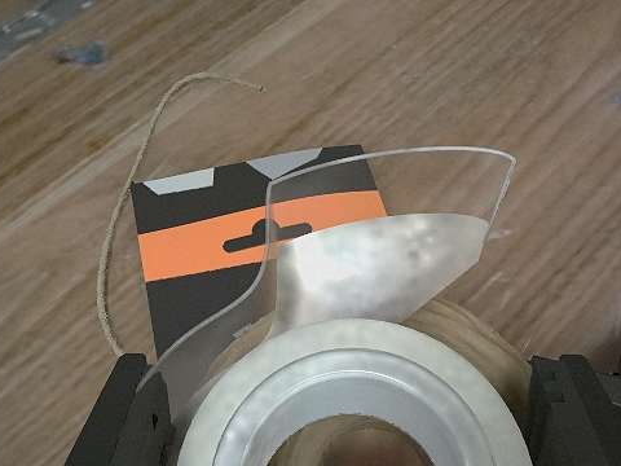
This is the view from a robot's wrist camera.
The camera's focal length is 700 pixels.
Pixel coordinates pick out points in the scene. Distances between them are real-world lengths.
Distance of the spot at (590, 159) relative to the spot at (162, 183)?
Answer: 0.165m
how far away is the spot at (291, 303) from the camera in this shot
Answer: 0.117m
What depth does the camera see the spot at (162, 183) at?
Answer: 0.263m
